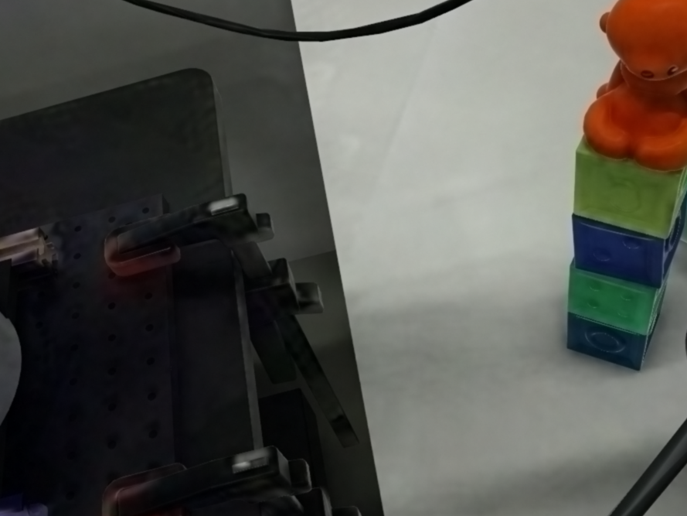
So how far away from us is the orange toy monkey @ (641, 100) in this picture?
About 38.7 centimetres.
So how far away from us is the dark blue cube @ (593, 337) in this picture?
About 55.9 centimetres.
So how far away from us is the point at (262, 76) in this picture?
About 114.6 centimetres.
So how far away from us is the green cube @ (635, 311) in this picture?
About 50.7 centimetres.
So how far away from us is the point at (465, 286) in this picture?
About 63.8 centimetres.
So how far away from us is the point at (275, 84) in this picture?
About 116.1 centimetres.
